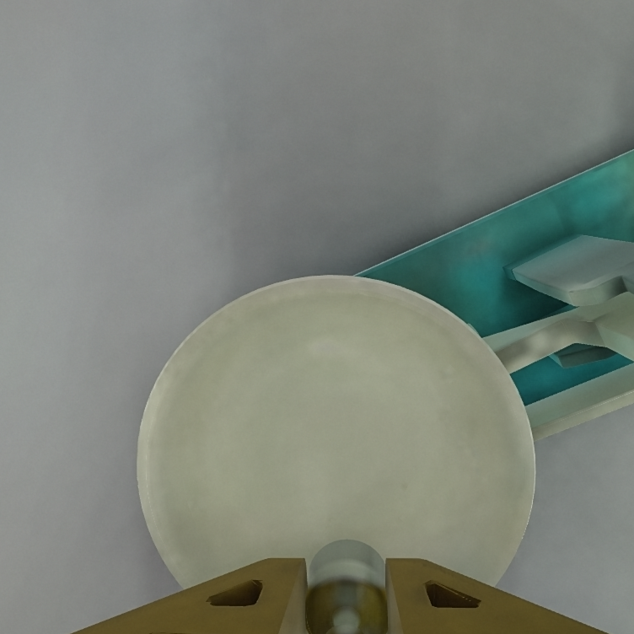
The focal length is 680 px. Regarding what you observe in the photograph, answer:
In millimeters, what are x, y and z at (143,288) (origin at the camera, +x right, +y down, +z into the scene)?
(-52, -8, 204)

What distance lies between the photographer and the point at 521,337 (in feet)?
0.450

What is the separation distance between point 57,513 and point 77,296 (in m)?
0.070

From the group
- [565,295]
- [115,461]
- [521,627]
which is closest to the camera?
[521,627]

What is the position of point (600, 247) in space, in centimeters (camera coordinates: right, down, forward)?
(5.9, -1.4, 14.0)

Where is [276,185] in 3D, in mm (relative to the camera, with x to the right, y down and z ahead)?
(-12, -38, 197)

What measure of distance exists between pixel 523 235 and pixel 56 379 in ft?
0.470

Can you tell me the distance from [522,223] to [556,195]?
1.1 cm

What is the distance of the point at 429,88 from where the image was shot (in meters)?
0.191

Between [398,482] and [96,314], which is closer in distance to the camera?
[398,482]

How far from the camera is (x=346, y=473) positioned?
132mm

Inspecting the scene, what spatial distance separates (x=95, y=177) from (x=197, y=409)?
10.4 cm

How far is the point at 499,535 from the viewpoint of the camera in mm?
121

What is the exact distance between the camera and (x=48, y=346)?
208 millimetres

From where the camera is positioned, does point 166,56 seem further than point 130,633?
Yes

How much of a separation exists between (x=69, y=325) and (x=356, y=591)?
0.148m

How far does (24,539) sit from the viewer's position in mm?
217

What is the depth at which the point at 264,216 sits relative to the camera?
0.199 metres

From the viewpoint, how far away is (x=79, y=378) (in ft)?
0.684

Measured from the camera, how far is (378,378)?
128mm

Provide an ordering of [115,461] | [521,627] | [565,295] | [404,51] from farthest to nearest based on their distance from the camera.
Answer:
[115,461]
[404,51]
[565,295]
[521,627]

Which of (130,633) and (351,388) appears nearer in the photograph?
(130,633)

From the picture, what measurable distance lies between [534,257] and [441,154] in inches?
1.79
